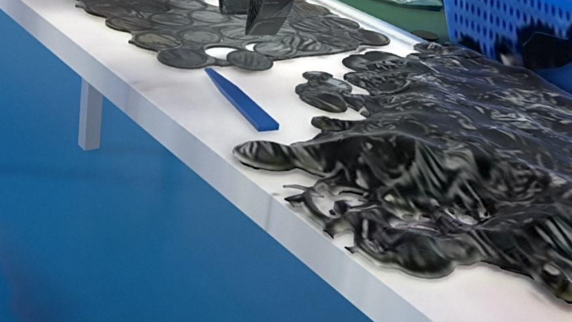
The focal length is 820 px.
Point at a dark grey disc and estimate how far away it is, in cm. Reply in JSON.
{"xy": [251, 63], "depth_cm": 67.5}
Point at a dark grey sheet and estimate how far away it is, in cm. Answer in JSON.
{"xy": [133, 14], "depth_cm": 75.6}
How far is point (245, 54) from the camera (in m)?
0.689
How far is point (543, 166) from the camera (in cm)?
53.0
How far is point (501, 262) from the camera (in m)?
0.440
